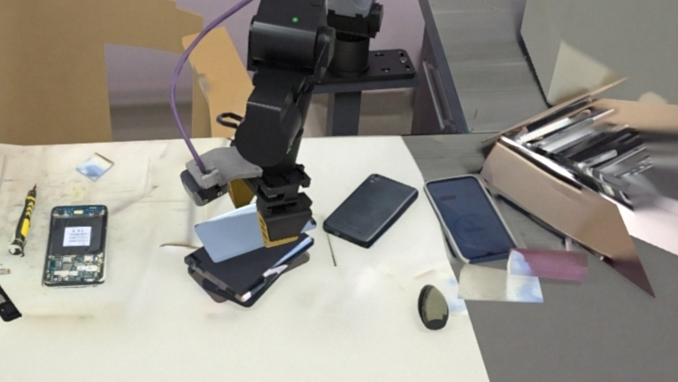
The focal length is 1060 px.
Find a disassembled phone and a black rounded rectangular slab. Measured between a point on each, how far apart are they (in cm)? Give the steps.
Disassembled phone: at (86, 237), depth ≈ 128.7 cm
Black rounded rectangular slab: at (345, 222), depth ≈ 131.8 cm
Offset in the image plane ≈ 31.7 cm
Depth offset = 131.8 − 128.7 = 3.1 cm
Straight-line distance = √(offset in the image plane² + depth offset²) = √(31.7² + 3.1²) = 31.9 cm
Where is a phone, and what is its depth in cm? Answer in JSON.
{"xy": [472, 230], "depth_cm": 131.5}
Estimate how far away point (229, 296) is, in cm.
120.3
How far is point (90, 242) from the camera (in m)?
1.281
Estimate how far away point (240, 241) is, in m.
1.213
